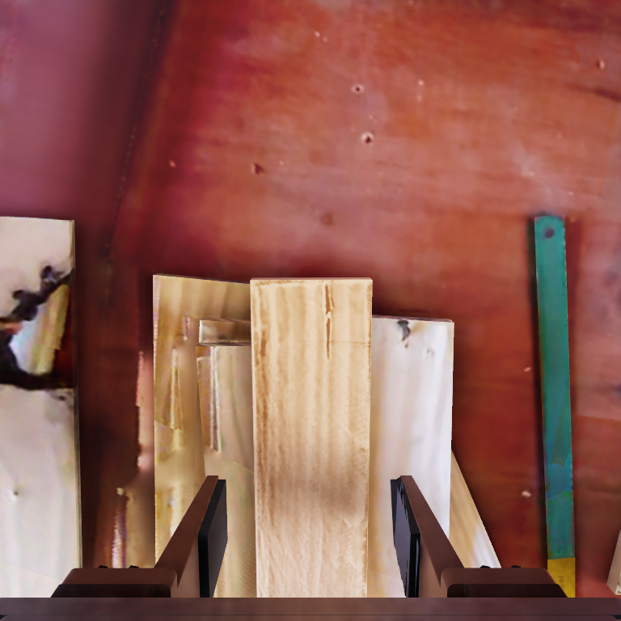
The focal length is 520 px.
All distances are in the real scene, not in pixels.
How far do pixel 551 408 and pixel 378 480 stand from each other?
82mm

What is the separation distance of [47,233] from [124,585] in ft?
0.46

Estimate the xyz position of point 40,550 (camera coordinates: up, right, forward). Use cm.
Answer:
(-10.6, -11.9, 23.0)

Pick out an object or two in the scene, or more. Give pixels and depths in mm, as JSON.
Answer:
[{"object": "short wooden slat", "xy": [297, 349], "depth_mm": 195}]

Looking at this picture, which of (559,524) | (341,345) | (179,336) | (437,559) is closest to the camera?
(437,559)

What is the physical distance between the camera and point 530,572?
0.13 meters

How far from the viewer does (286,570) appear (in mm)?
210

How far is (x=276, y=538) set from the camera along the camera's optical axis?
0.21 meters

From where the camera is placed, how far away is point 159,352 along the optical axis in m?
0.22

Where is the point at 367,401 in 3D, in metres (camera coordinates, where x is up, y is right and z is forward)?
(-0.035, 0.022, 0.199)

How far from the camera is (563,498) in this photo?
0.23m

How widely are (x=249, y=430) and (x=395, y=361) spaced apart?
0.07 m

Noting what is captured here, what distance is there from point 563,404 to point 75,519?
22.0 centimetres

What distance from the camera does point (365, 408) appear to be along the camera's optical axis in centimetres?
19.9

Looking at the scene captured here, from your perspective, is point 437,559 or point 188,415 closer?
point 437,559

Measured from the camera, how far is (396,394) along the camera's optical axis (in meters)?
0.21

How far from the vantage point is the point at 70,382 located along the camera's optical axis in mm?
219

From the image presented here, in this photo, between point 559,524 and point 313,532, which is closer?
point 313,532
